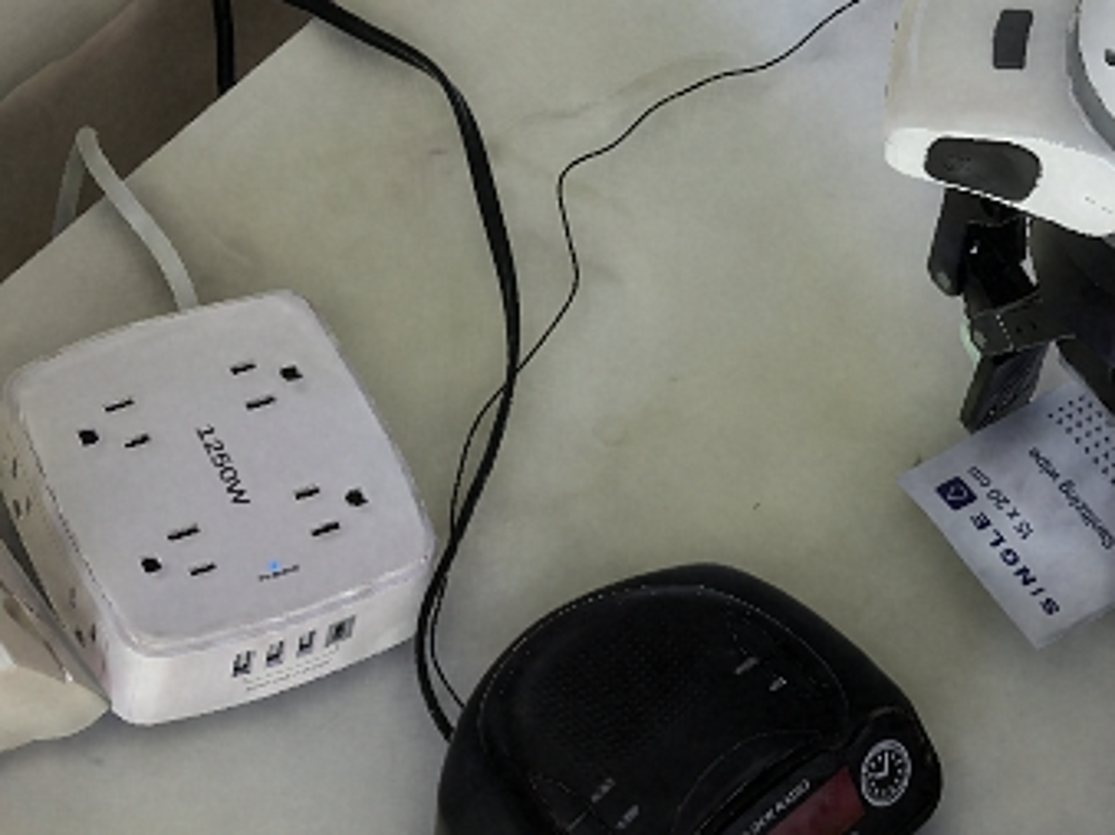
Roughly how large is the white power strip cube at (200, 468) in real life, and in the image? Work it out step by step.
True span ≈ 11.3 cm
Edges: (142, 322), (288, 686)
Span in the image = √((288 − 142)² + (686 − 322)²) = 392 px
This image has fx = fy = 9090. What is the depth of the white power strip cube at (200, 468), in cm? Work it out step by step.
Depth = focal length × true span ÷ span in the image = 9090 × 11.3 ÷ 392 = 262.0 cm
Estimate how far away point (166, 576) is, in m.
2.540
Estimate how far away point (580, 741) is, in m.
2.518
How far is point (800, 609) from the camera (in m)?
2.563
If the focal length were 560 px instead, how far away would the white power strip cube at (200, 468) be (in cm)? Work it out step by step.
Depth = focal length × true span ÷ span in the image = 560 × 11.3 ÷ 392 = 16.1 cm
